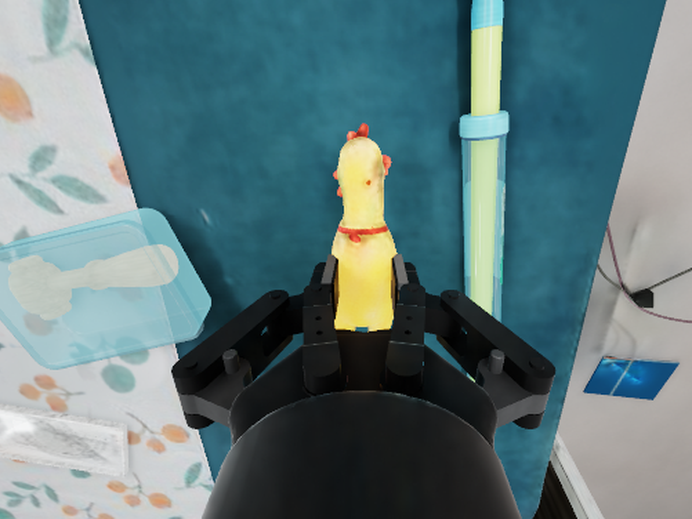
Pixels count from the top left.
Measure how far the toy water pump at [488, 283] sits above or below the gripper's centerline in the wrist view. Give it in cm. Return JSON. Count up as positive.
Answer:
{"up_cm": -3.2}
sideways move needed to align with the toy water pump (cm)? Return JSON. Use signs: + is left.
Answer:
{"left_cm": -9.1}
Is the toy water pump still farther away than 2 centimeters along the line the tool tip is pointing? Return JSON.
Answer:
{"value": true}
